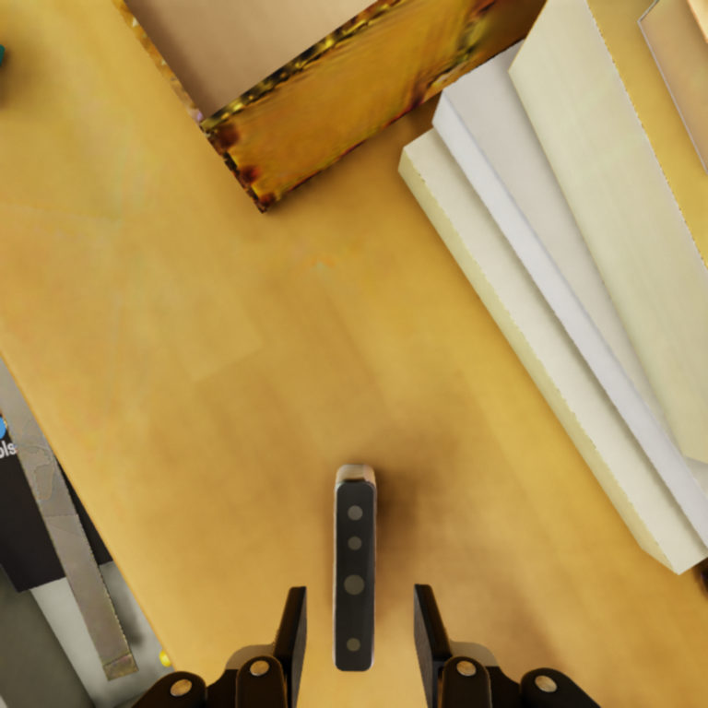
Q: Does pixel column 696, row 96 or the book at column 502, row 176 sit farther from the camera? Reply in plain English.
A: I think the book at column 502, row 176.
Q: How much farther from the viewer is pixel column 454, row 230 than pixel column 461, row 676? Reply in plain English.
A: Looks like 65 millimeters.
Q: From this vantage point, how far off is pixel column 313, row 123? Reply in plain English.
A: Somewhere near 151 millimeters.
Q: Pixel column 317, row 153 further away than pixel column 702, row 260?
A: yes
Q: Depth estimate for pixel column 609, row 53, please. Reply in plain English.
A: That's 98 millimeters.
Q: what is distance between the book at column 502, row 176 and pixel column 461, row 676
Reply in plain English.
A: Somewhere around 145 millimeters.
